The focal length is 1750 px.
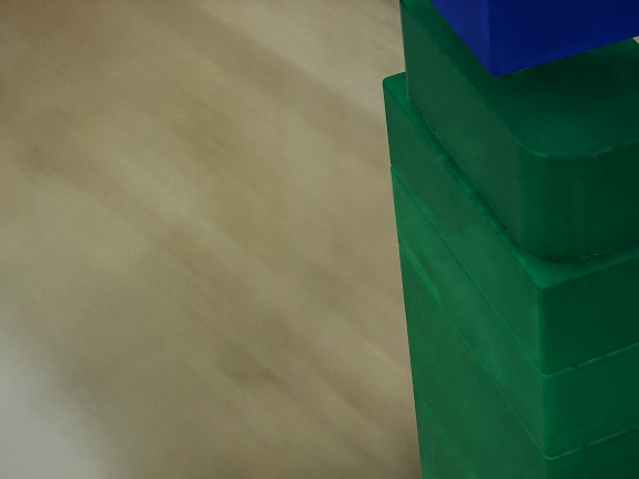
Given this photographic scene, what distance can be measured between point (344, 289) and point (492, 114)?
0.587 ft

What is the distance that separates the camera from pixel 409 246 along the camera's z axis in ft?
1.066

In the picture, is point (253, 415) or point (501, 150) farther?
point (253, 415)

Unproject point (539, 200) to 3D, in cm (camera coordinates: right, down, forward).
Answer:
(3.3, -0.6, 25.9)

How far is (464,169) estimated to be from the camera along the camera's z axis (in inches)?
11.21

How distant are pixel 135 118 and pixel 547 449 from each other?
0.812 feet

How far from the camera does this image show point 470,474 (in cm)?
33.5

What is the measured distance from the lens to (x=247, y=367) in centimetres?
42.1

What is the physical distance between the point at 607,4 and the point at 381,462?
181 millimetres

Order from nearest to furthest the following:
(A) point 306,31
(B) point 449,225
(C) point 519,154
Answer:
(C) point 519,154
(B) point 449,225
(A) point 306,31

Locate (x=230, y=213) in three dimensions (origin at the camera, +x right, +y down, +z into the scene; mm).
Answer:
(-24, -7, 467)

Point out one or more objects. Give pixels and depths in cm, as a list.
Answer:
- green toy brick [525, 153]: 25.6 cm

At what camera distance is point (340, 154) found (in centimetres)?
48.2

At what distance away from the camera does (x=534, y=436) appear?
289 millimetres

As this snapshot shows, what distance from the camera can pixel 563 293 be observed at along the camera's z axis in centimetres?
26.5

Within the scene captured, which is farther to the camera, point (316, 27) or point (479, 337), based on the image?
point (316, 27)

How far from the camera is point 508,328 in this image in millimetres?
284
